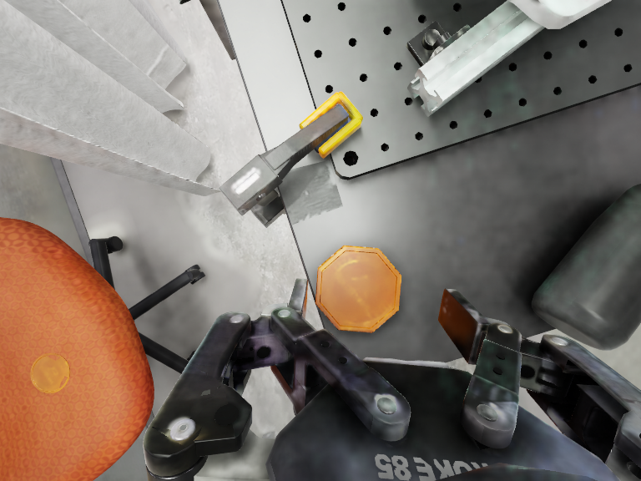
Question: How far to go forward till I'm level with the orange octagonal block at (345,296)? Round it.
Answer: 0.03 m

Question: If I want the fingers aimed exactly at the orange octagonal block at (345,296), how do I shift them without going forward? Round it.
Answer: left 0.01 m / down 0.02 m

Question: Tell me the sideways distance I'd have to cover to line up with the spot at (446,278). Round it.
Answer: right 0.07 m

